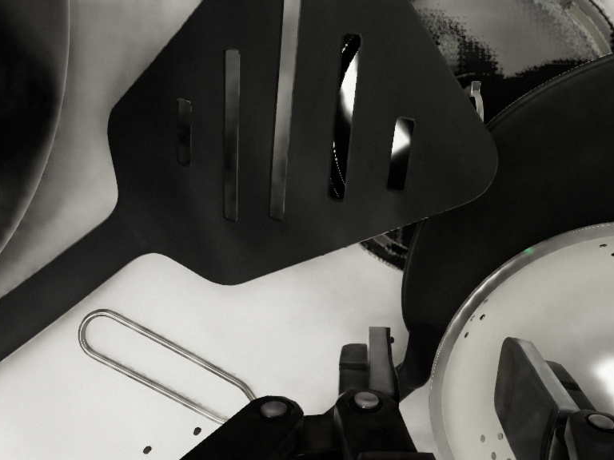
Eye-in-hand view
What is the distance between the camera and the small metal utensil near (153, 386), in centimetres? 21.4
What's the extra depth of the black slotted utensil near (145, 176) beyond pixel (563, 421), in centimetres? 6.7
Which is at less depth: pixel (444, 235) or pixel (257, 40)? pixel (257, 40)
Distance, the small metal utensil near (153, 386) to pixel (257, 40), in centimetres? 12.7
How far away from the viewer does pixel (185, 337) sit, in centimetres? 21.1
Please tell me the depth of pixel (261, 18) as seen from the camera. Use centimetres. 15.0
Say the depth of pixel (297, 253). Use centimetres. 17.9
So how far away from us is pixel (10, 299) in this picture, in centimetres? 19.7
